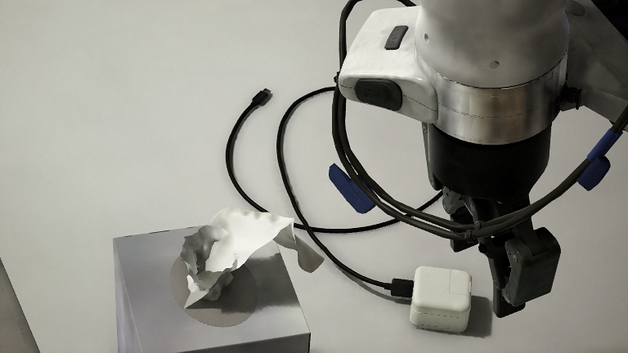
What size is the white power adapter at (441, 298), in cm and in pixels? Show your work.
True span ≈ 5.0 cm
Edges: (437, 330), (445, 268)
Span in the image = √((445 − 437)² + (330 − 268)²) = 63 px
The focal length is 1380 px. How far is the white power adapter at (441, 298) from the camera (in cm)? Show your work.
Depth = focal length × true span / span in the image = 1380 × 5.0 / 63 = 109.5 cm
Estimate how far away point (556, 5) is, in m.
0.734
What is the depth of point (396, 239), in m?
1.141
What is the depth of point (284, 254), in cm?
112.1
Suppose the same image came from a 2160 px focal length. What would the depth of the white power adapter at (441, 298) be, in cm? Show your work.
Depth = focal length × true span / span in the image = 2160 × 5.0 / 63 = 171.4 cm
